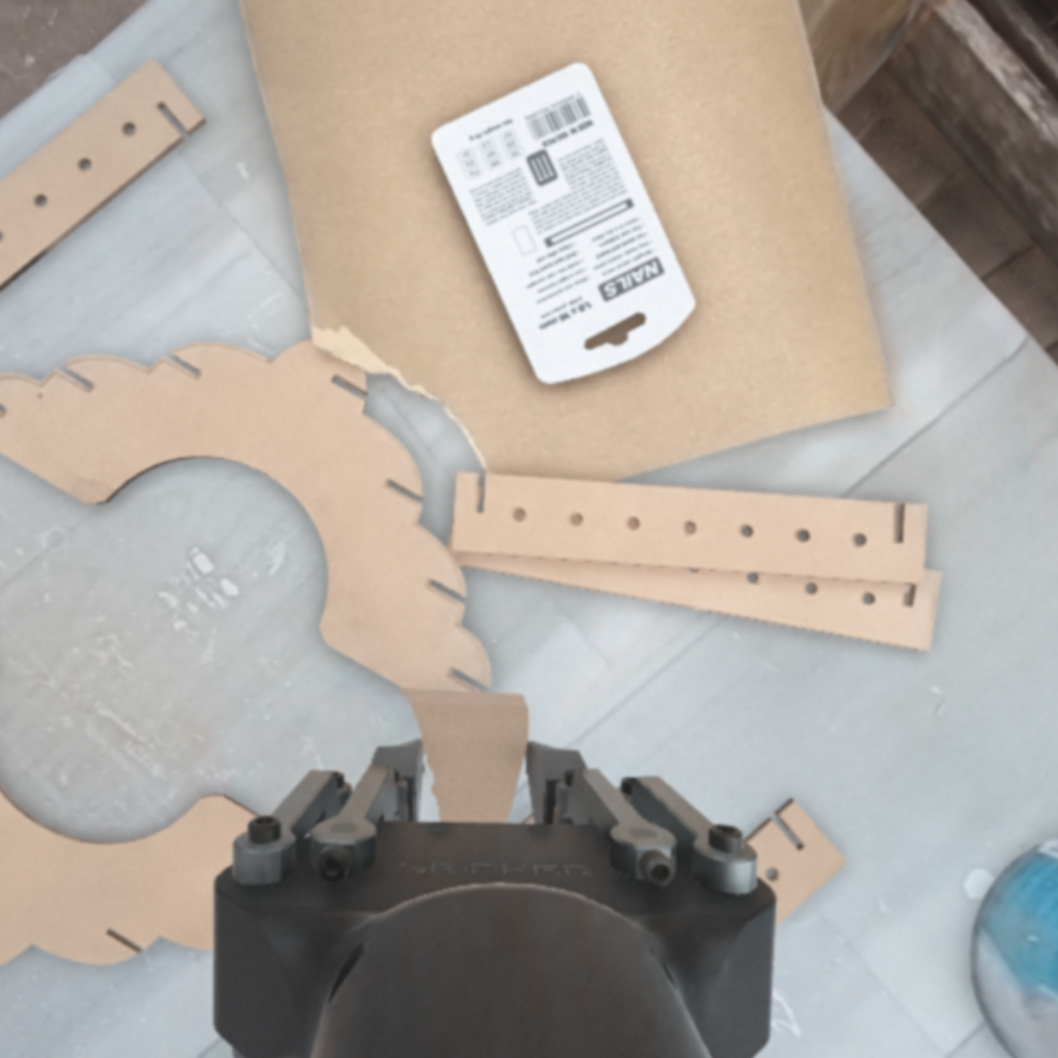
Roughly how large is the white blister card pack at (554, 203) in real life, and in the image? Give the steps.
Actual size ~ 12.1 cm
Opposite edges: (507, 96), (625, 360)
Apparent size = sqrt((625 - 507)**2 + (360 - 96)**2) = 289 px
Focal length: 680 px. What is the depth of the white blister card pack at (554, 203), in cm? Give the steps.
Depth = focal length * actual size / apparent size = 680 * 12.1 / 289 = 28.5 cm
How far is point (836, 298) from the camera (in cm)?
28.3
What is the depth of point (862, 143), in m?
0.566
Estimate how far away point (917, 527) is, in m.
0.285
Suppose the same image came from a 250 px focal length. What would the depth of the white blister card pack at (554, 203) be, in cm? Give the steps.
Depth = focal length * actual size / apparent size = 250 * 12.1 / 289 = 10.5 cm
